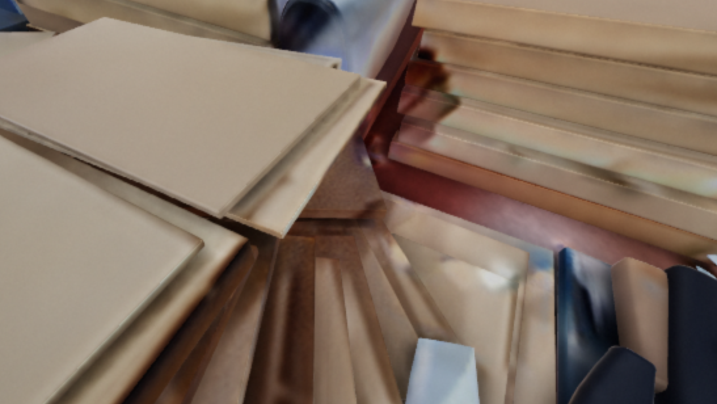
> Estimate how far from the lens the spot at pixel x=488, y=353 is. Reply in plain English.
Its depth is about 12.0cm.
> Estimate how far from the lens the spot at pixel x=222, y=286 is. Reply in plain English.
Its depth is about 7.0cm.
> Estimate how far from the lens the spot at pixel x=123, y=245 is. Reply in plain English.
Its depth is about 6.8cm.
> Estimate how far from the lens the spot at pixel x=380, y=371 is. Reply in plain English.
Its depth is about 10.0cm.
